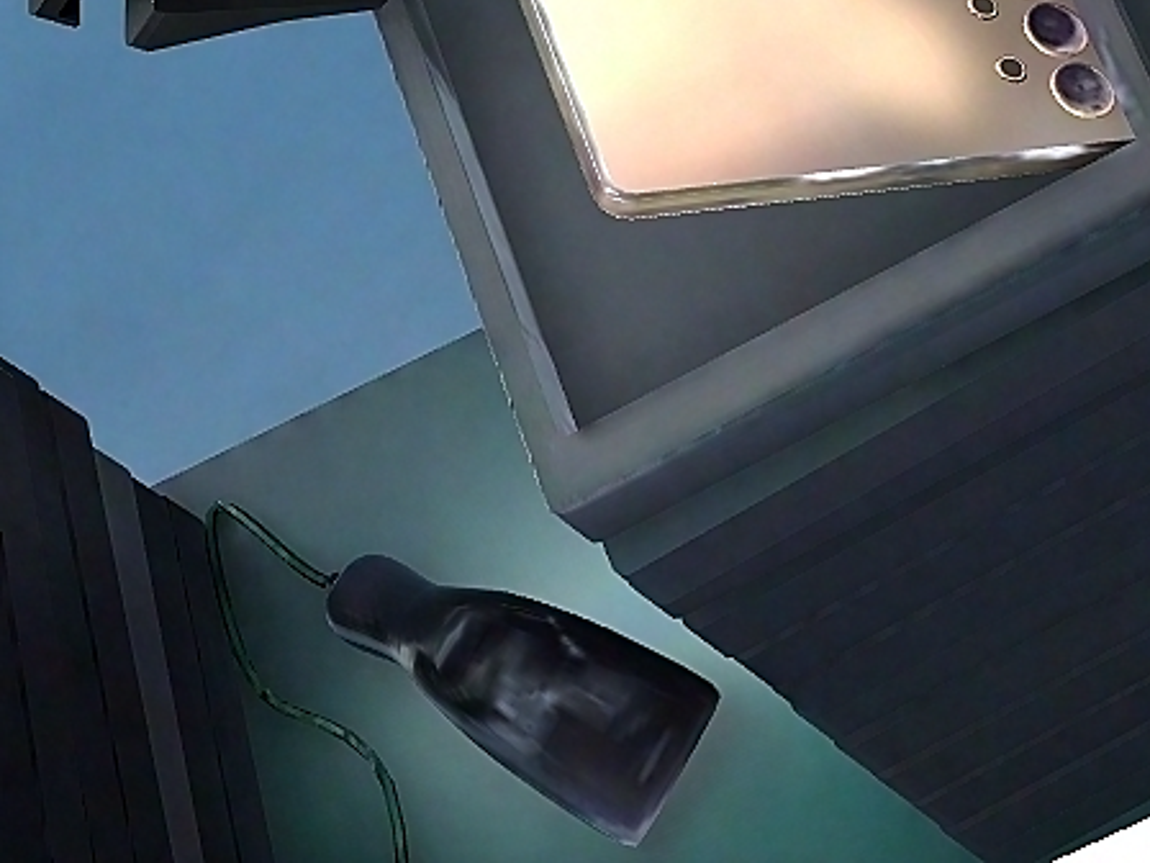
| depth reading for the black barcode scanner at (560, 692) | 1.55 m |
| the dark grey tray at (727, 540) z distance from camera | 1.27 m |
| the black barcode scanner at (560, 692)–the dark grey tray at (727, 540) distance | 0.31 m |
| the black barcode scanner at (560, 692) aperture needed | 0.06 m |
